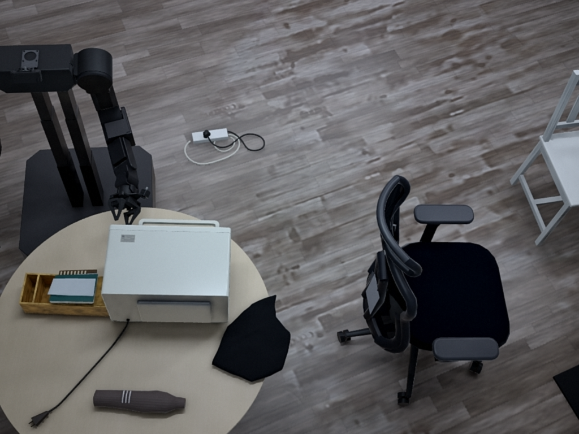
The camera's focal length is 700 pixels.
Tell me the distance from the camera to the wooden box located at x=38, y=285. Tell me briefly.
Roughly 2.51 m from the viewpoint.

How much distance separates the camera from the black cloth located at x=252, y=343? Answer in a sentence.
That's 2.52 m.

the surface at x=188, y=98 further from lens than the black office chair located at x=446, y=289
Yes.

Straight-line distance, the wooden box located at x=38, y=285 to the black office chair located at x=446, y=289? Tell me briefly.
Approximately 1.63 m.

